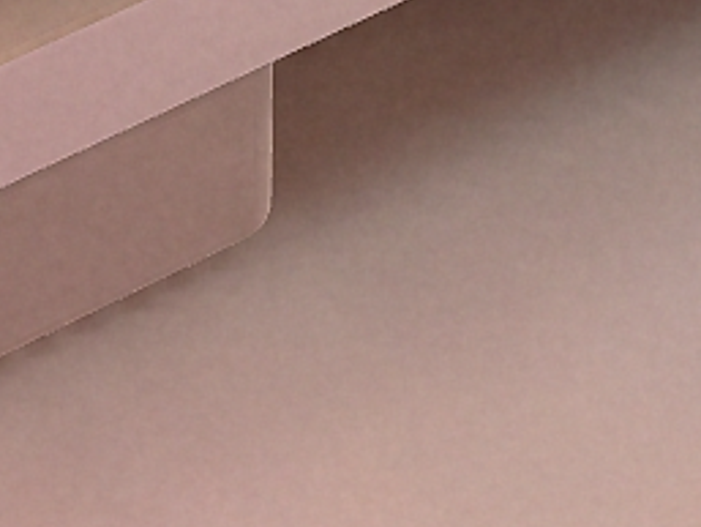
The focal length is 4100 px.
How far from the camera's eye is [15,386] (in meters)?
0.866

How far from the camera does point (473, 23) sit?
94.1cm

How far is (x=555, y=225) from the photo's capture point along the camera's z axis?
900 millimetres

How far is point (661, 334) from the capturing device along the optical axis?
880mm

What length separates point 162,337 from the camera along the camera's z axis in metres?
0.876

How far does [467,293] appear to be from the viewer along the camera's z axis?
2.908 ft
